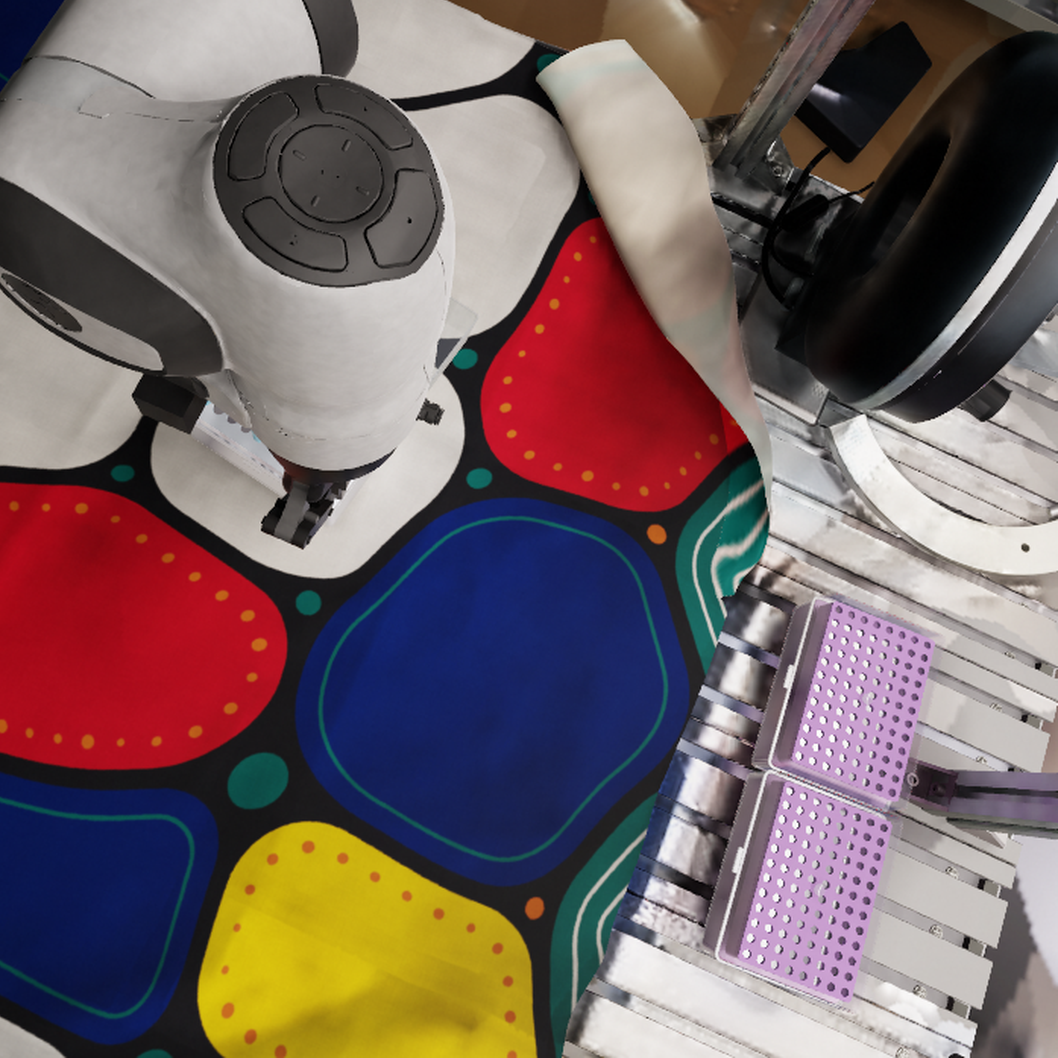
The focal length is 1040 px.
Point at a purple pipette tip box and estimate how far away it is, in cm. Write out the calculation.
Pixel: (802, 832)
Edges: (777, 985), (831, 791)
Apparent size = √((831 − 777)² + (985 − 791)²) = 201 px
Actual size ≈ 11.7 cm
Depth = focal length × actual size / apparent size = 1040 × 11.7 / 201 = 60.5 cm
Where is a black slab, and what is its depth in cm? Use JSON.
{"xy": [855, 85], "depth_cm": 171.5}
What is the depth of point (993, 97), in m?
0.583
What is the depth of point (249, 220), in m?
0.305
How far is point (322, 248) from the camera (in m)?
0.309
